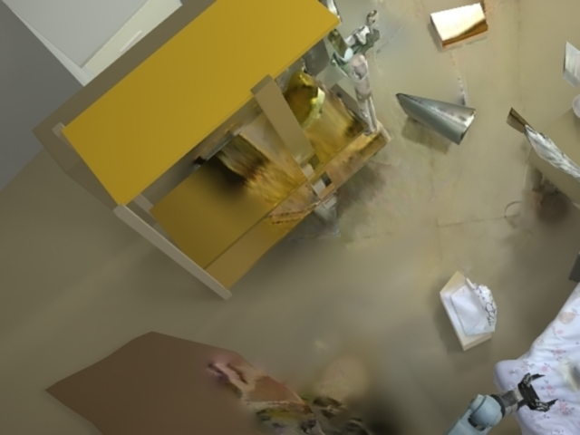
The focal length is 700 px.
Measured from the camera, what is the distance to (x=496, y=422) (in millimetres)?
2117

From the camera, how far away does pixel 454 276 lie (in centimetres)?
297.3

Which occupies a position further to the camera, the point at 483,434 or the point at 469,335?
the point at 469,335

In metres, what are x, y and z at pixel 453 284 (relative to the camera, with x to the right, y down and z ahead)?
(0.696, 0.283, 2.962)

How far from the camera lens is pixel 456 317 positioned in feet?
9.54

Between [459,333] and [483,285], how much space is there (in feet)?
0.73

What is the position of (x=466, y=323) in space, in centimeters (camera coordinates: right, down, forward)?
(72.6, 43.5, 286.8)

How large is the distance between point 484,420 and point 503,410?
0.279ft

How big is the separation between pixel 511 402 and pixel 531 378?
18.0 cm

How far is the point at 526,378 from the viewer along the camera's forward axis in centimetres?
226.2

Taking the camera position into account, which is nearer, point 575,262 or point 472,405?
point 472,405

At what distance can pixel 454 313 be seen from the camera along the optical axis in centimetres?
291.7

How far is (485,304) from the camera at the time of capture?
2872 mm

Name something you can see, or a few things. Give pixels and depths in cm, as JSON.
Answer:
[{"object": "beige carton", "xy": [473, 341], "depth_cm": 286.0}, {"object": "white cloth", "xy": [474, 312], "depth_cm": 287.0}]

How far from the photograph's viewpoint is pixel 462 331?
288.2 cm

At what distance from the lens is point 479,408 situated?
2.11m

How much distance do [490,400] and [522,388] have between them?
6.78 inches

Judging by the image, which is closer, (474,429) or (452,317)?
(474,429)
